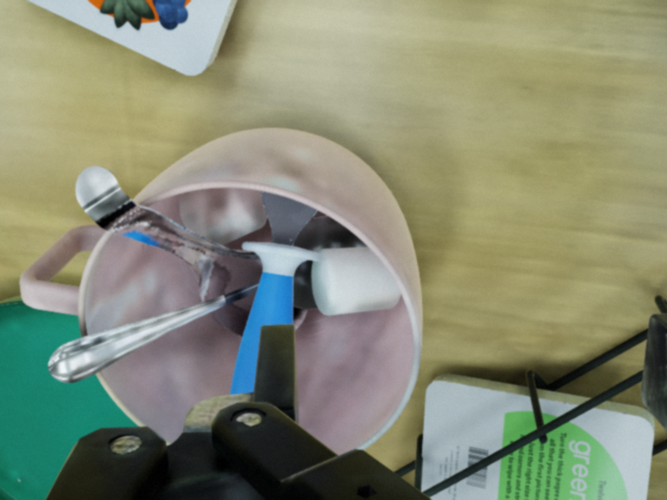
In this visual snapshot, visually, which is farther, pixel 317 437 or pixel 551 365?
pixel 551 365

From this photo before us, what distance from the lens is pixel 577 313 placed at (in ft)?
1.140

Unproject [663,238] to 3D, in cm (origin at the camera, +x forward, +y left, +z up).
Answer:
(32.6, -14.1, 0.5)

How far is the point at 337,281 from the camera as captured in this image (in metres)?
0.298

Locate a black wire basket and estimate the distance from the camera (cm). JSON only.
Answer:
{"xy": [540, 429], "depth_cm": 31.3}

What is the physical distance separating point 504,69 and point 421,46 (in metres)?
0.034

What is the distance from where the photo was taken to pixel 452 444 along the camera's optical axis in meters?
0.362

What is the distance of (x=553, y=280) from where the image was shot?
13.43 inches

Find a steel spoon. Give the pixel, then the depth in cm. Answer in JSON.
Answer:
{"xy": [67, 368], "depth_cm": 26.8}

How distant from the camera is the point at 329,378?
13.22 inches

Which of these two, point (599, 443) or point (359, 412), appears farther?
point (599, 443)

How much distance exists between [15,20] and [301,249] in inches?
6.27

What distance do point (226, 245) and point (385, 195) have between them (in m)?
0.092

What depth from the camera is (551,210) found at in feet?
1.069

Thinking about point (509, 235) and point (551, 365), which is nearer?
point (509, 235)

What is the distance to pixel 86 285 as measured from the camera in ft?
0.867

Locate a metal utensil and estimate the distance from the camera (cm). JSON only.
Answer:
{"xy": [110, 209], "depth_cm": 22.9}

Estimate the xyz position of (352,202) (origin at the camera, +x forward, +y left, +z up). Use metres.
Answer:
(0.252, -0.006, 0.016)

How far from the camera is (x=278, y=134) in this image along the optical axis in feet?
0.946

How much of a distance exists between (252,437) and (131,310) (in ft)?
0.704
